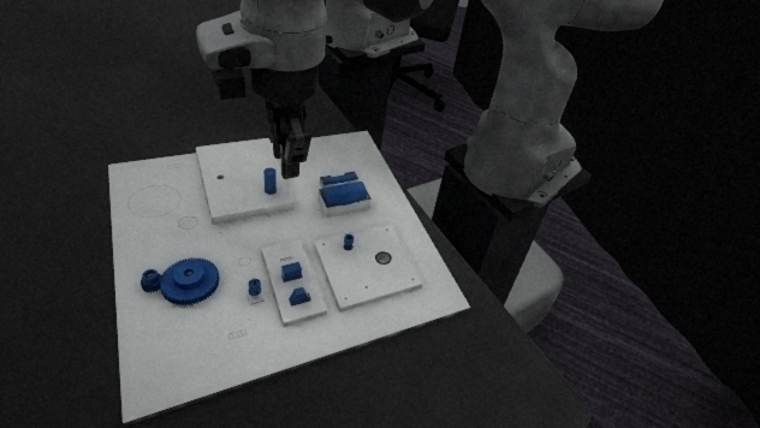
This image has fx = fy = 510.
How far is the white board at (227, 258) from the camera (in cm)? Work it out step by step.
Real size ~ 38.5 cm
Edges: (115, 296), (407, 198)
Size in pixels = sqrt((407 - 115)**2 + (296 - 198)**2) = 308 px
Depth = focal length * real size / size in pixels = 510 * 38.5 / 308 = 63.8 cm
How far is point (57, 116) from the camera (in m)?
0.783
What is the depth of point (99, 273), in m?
0.602
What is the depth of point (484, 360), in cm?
61.8
